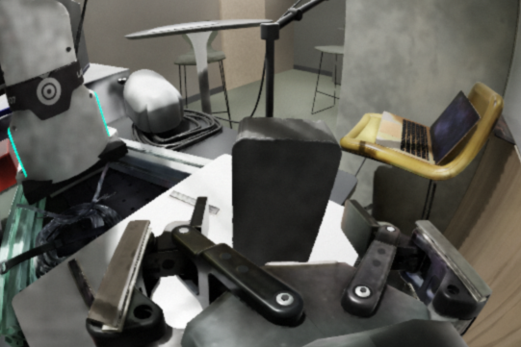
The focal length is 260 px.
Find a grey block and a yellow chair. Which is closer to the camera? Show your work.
Grey block: at (270, 206), depth: about 13.5 cm
Yellow chair: at (368, 128), depth: about 86.1 cm
Depths: 13.5 < 86.1
Closer: grey block
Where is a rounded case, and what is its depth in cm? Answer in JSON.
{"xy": [160, 107], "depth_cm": 46.7}
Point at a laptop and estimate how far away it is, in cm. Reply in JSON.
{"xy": [451, 125], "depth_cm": 64.5}
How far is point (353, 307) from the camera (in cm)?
6.5
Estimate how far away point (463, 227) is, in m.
0.718
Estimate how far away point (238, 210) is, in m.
0.138
